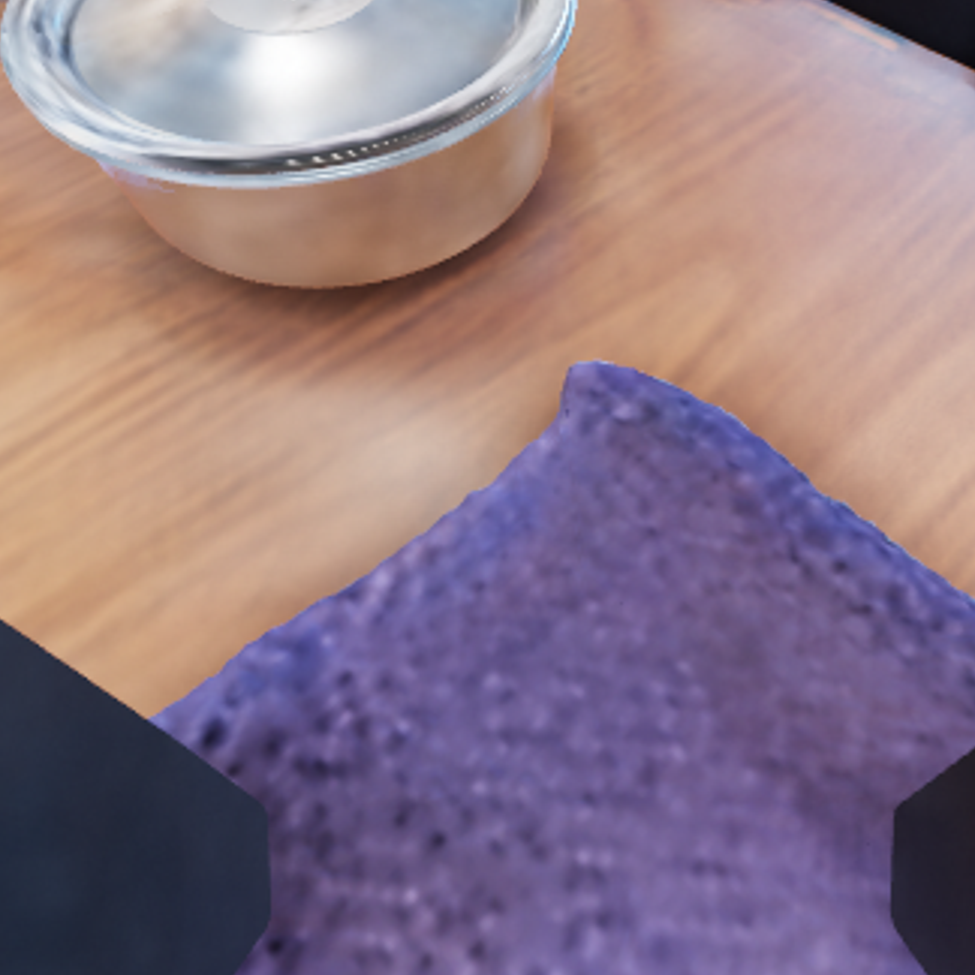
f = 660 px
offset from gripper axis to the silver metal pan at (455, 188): 0.9 inches left; 3.4 inches up
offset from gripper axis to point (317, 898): 1.2 inches left; 0.4 inches down
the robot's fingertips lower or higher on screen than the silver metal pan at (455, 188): lower
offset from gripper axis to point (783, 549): 1.1 inches right; 1.1 inches up
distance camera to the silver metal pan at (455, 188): 4.5 inches
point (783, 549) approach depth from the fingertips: 1.1 inches
